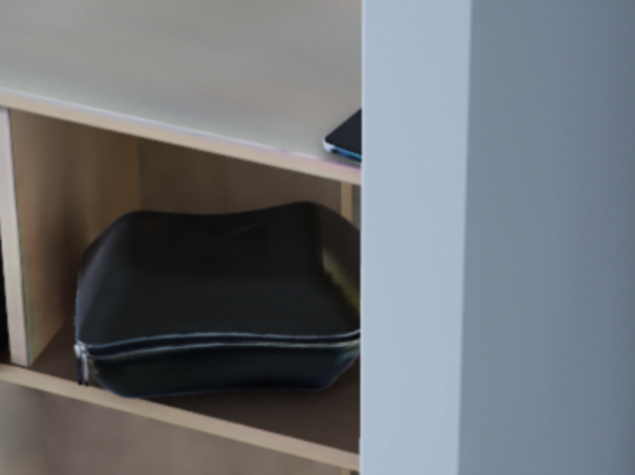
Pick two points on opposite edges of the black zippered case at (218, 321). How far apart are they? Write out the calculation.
Real size ≈ 14.5 cm
Edge pixels: (214, 214), (222, 390)
Apparent size = √((222 - 214)² + (390 - 214)²) = 176 px
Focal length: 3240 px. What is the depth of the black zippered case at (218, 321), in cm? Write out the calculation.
Distance from the camera = focal length × real size / apparent size = 3240 × 14.5 / 176 = 266.9 cm
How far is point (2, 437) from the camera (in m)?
3.153
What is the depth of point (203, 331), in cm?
258.9
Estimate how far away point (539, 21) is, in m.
0.976
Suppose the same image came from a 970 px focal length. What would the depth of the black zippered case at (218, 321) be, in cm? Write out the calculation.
Distance from the camera = focal length × real size / apparent size = 970 × 14.5 / 176 = 79.9 cm
